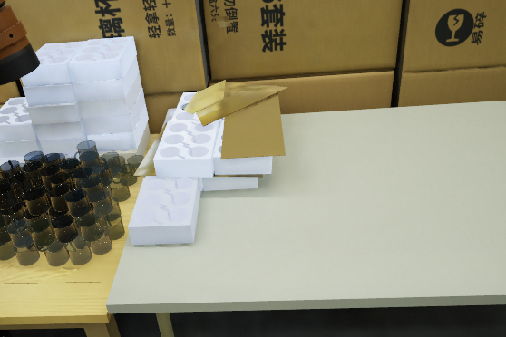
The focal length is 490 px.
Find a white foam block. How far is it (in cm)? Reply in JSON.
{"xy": [153, 212], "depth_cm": 120.7}
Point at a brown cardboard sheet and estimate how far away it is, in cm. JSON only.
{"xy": [239, 95], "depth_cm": 156.4}
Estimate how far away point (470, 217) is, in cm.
114.8
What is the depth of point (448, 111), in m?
1.589
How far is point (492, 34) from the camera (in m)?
1.542
